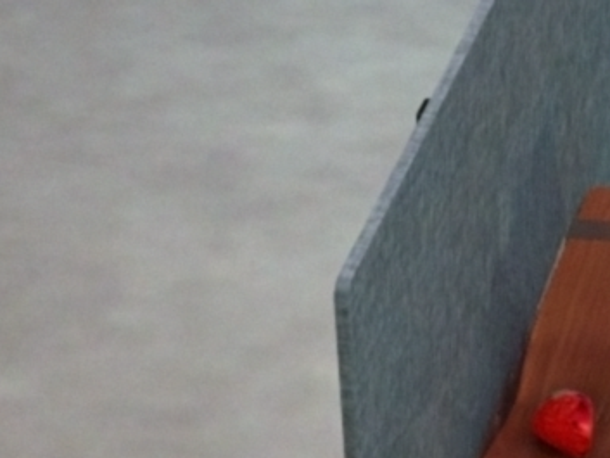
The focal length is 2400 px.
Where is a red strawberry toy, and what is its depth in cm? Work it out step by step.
Location: (567, 431)
Edges: (539, 406), (590, 432)
Size in pixels = sqrt((590 - 539)^2 + (432 - 406)^2) = 57 px
True size ≈ 4.1 cm
Depth = focal length * true size / size in pixels = 2400 * 4.1 / 57 = 172.6 cm
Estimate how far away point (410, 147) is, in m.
1.406
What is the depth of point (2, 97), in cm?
335.4
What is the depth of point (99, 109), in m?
3.331
